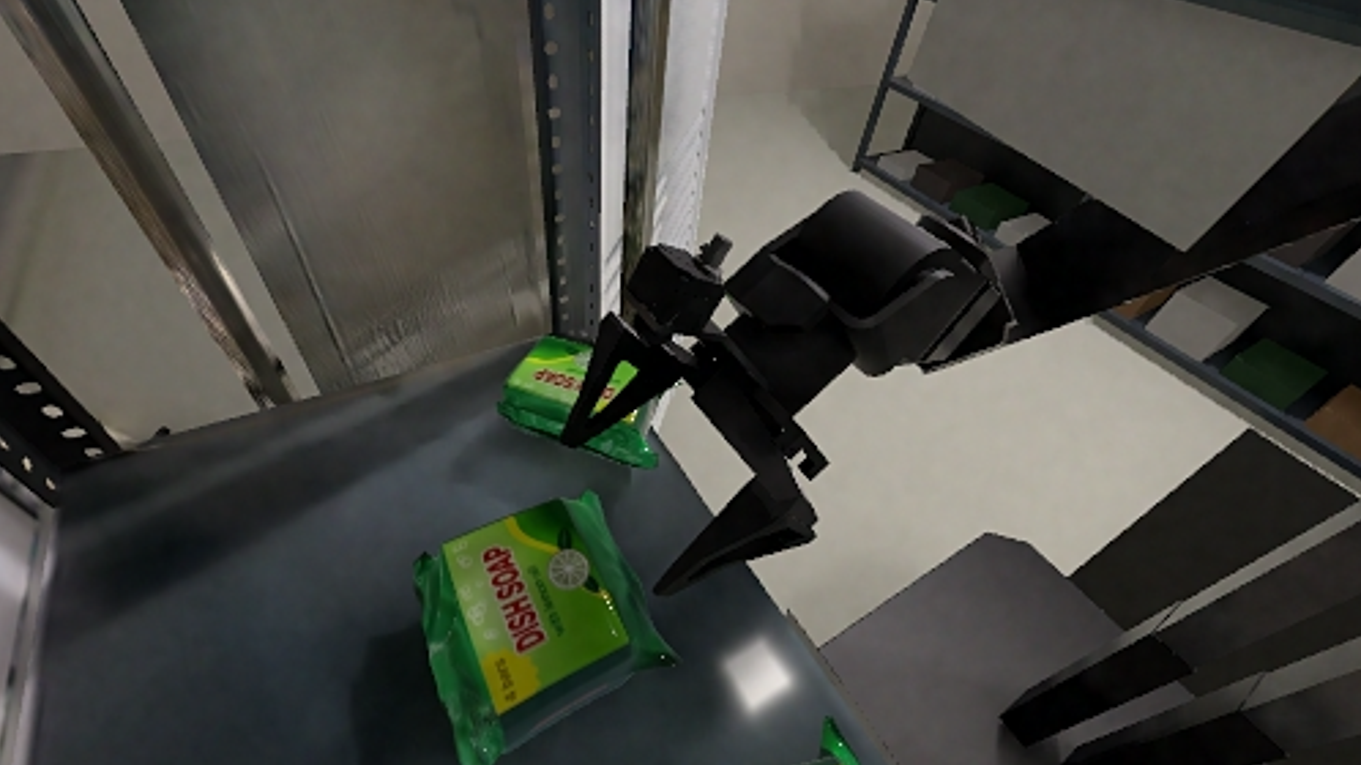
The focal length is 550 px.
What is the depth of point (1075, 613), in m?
1.042
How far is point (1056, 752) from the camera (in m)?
0.869
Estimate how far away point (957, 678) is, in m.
0.930
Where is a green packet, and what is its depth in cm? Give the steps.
Position in the image: (537, 602)
Edges: (476, 527), (570, 712)
Apparent size = √((570 − 476)² + (712 − 527)²) = 208 px
Physical size ≈ 10.9 cm
Depth = focal length × physical size / apparent size = 550 × 10.9 / 208 = 28.8 cm
